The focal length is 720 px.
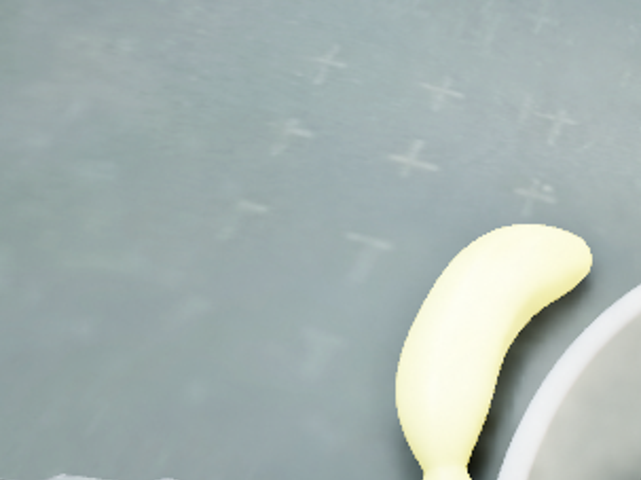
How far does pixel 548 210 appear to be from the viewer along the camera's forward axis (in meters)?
0.250

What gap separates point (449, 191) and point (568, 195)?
0.044m

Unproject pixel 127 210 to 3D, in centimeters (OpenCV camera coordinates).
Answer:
(-6.7, -1.1, 27.8)

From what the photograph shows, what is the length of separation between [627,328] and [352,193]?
0.168m

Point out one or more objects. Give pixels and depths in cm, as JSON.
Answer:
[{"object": "yellow banana", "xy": [460, 328], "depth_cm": 19.4}]

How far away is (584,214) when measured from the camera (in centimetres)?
24.6

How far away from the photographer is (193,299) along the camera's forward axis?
0.827 feet

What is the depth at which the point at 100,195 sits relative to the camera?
0.933ft

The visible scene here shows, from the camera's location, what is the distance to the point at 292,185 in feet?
0.899

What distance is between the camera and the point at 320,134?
0.287 metres

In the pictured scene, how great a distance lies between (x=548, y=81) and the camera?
28.6 cm

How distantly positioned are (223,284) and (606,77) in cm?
17.4

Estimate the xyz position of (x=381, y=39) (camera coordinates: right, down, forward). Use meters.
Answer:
(0.028, -0.088, 0.314)

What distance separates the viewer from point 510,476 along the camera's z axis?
0.094 m

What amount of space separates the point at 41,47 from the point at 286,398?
0.670ft
